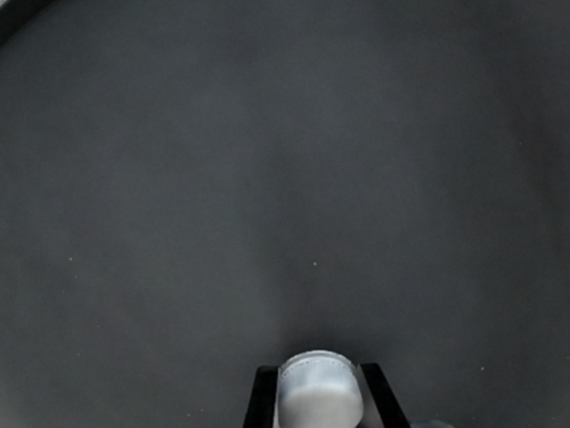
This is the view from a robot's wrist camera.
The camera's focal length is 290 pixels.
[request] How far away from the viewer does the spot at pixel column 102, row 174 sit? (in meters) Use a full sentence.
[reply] The spot at pixel column 102, row 174 lies at roughly 0.090 meters from the camera.
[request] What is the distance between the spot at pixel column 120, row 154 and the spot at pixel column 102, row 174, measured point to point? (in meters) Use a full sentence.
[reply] From the spot at pixel column 120, row 154 to the spot at pixel column 102, row 174 it is 0.011 meters.
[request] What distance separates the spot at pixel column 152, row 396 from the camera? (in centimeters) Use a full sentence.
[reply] From where the picture was taken, the spot at pixel column 152, row 396 is about 9.6 centimeters away.
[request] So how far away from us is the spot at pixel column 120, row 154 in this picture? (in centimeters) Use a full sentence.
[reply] Measured from the camera, the spot at pixel column 120, row 154 is 9.0 centimeters away.
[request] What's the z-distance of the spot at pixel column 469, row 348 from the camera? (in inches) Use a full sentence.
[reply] The z-distance from the camera to the spot at pixel column 469, row 348 is 3.7 inches.
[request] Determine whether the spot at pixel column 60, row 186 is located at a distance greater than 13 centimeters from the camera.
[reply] no
